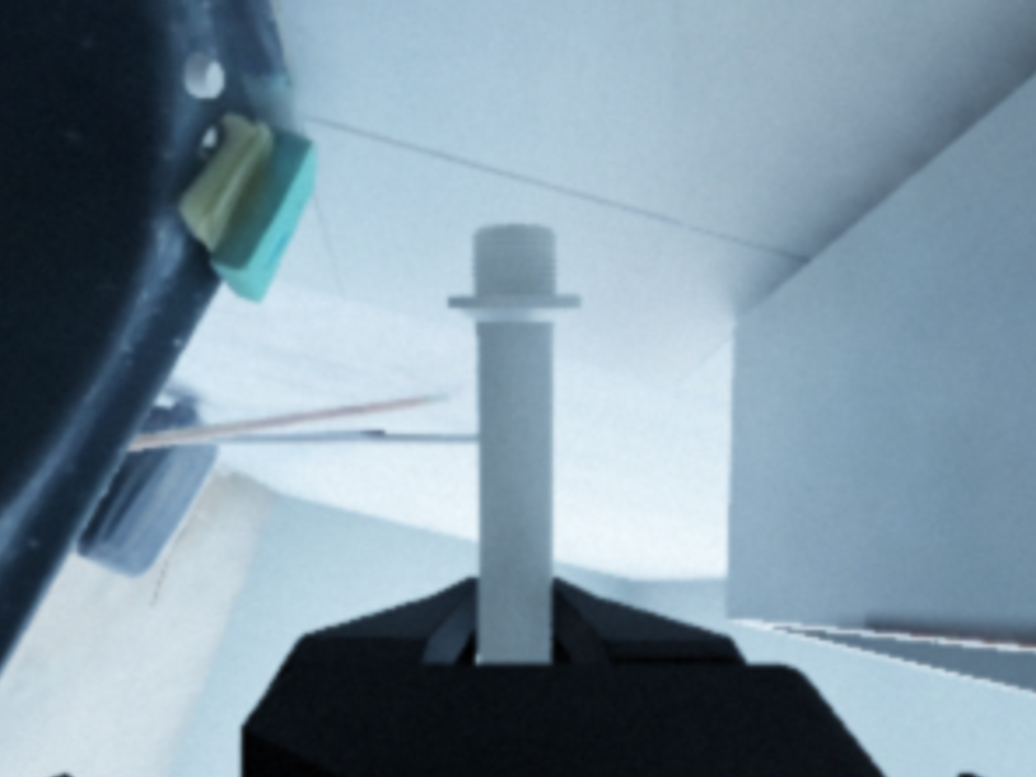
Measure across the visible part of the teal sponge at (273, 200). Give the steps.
Actual span ≈ 12.1 cm
Edges: (231, 289), (304, 136)
Span in pixels = √((304 − 231)² + (289 − 136)²) = 170 px
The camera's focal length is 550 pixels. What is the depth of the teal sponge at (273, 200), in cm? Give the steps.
Distance from the camera = focal length × actual span ÷ span in pixels = 550 × 12.1 ÷ 170 = 39.1 cm
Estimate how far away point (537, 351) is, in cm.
12.6
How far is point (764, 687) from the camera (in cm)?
6.6
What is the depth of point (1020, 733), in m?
1.282
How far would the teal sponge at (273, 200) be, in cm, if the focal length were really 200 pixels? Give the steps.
Distance from the camera = focal length × actual span ÷ span in pixels = 200 × 12.1 ÷ 170 = 14.2 cm
